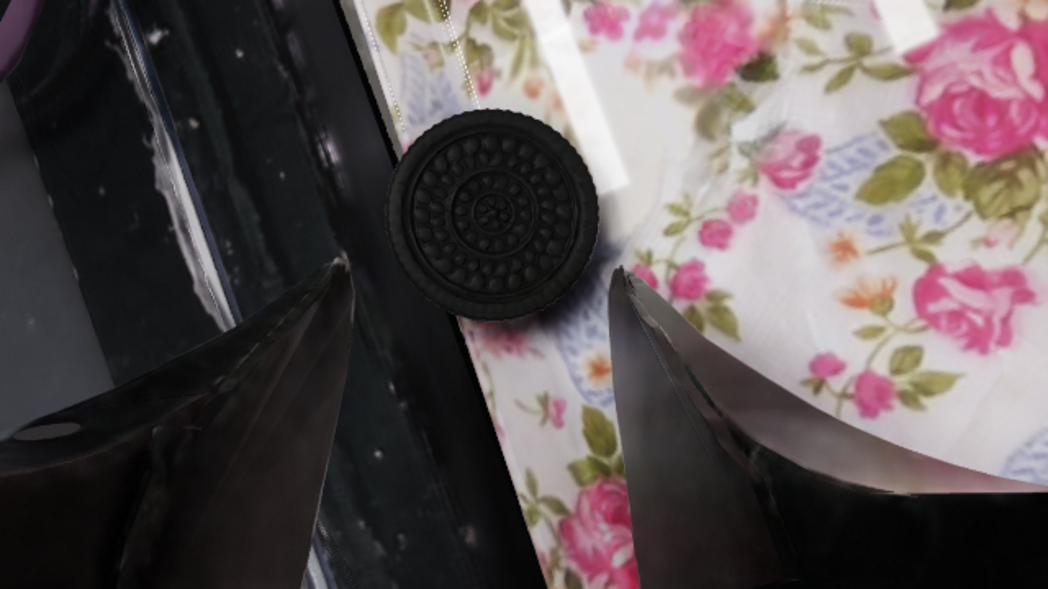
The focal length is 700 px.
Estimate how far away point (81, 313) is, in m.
0.224
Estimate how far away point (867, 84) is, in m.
0.136
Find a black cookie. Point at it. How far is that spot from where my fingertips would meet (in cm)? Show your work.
Where the fingertips would meet: pixel (481, 247), depth ≈ 13.6 cm
Black cookie: pixel (495, 182), depth ≈ 14.8 cm
Ahead = object depth - fingertip depth = 14.8 - 13.6 = 1.2 cm
Right of the fingertips ≈ 0.2 cm
Down from the fingertips ≈ -1.5 cm
Distance = √(ahead² + right² + down²) = √(1.2² + 0.2² + (-1.5)²) = 1.9 cm
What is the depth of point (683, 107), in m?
0.149
